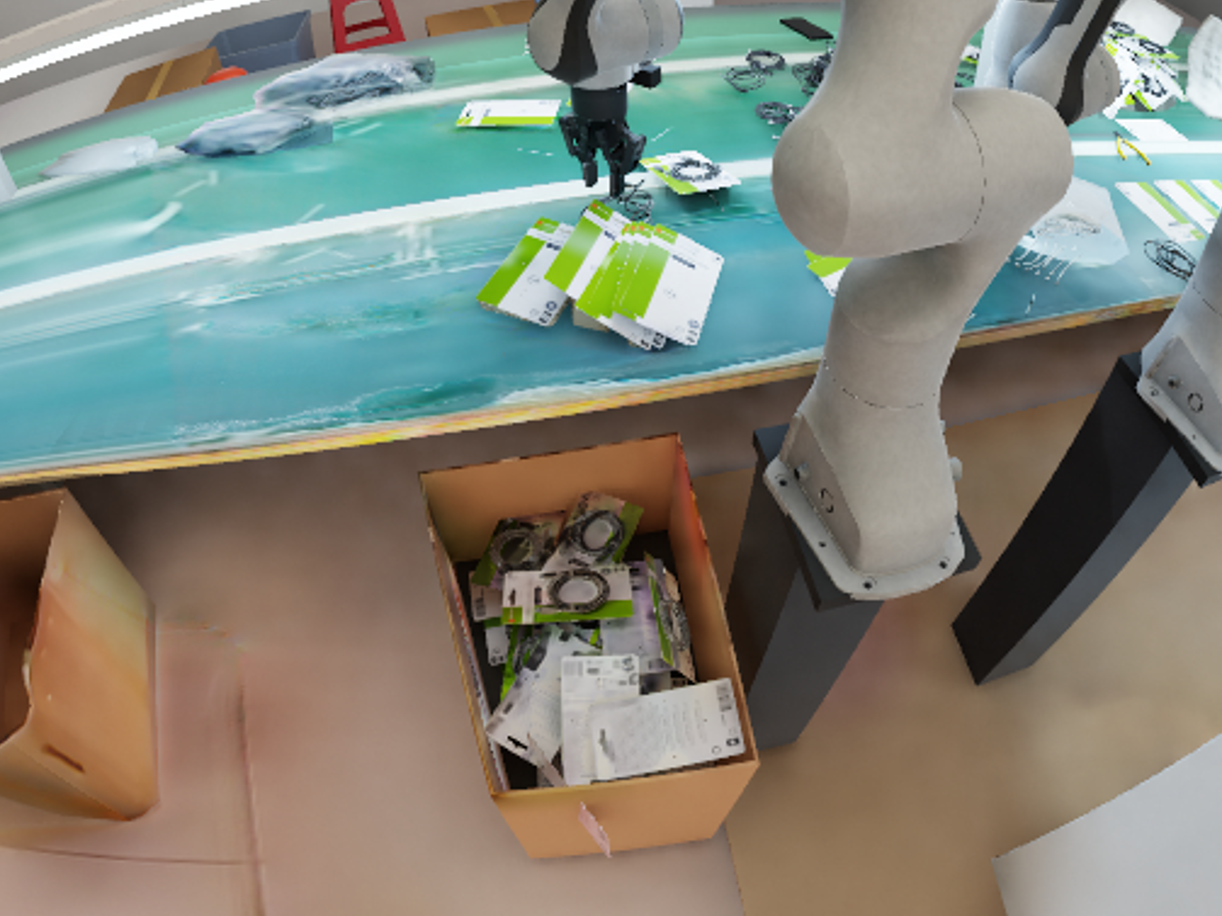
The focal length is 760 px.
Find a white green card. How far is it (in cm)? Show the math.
Position in the image: (671, 268)
Opposite edges: (636, 265), (709, 301)
Apparent span = sqrt((709 - 636)^2 + (301 - 265)^2) = 81 px
True span ≈ 10.0 cm
Distance from the camera = focal length * true span / apparent span = 760 * 10.0 / 81 = 93.8 cm
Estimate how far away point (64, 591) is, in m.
1.113
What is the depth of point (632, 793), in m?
0.778
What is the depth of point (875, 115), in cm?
41.0
